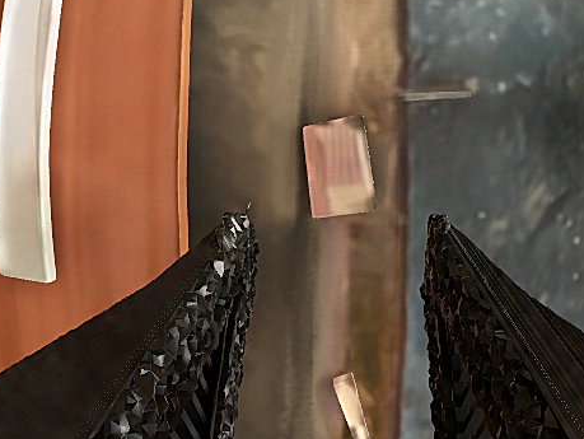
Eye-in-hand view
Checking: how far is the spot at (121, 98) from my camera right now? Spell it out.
one hundred forty-three millimetres
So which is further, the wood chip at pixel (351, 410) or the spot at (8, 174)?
the wood chip at pixel (351, 410)
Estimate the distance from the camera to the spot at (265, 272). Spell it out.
one hundred seventy-three millimetres
